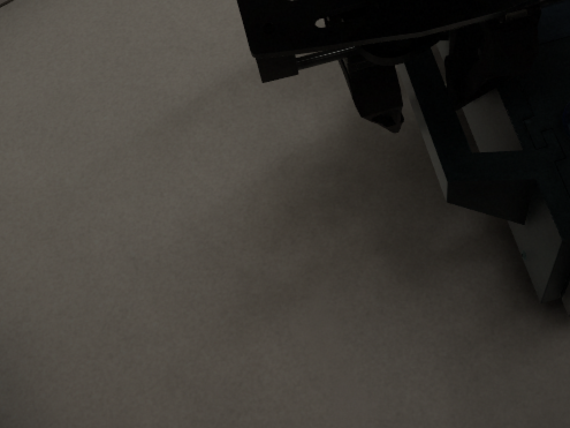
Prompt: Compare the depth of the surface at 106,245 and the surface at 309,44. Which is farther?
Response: surface at 106,245

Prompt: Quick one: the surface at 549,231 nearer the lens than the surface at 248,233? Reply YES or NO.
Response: YES

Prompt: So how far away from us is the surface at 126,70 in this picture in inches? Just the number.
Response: 20.1

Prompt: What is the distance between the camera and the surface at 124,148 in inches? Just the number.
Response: 19.0

